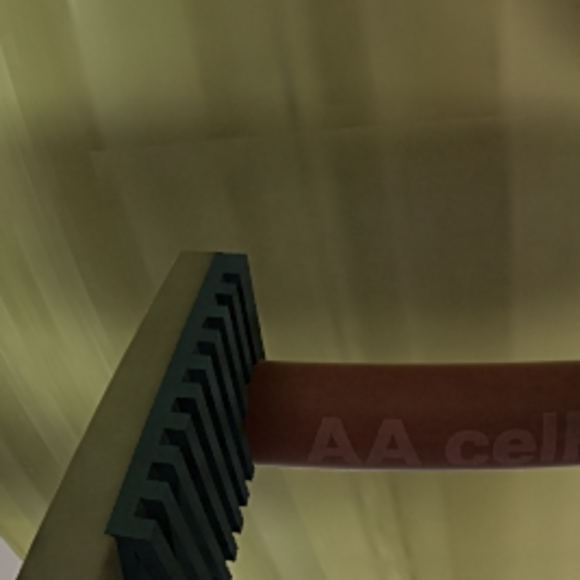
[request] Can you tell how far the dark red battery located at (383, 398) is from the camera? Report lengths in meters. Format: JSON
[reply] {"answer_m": 0.082}
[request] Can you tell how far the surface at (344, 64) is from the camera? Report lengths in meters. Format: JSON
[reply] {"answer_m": 0.136}
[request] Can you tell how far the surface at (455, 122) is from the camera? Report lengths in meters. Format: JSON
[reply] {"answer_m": 0.139}
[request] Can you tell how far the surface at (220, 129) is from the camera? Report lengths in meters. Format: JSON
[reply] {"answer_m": 0.151}
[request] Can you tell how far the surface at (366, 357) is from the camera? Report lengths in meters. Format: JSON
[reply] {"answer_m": 0.186}
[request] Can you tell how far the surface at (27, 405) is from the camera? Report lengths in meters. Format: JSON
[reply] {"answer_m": 0.230}
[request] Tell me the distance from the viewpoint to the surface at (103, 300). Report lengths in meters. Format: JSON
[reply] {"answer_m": 0.190}
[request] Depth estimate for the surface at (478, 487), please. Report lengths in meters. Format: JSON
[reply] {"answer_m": 0.216}
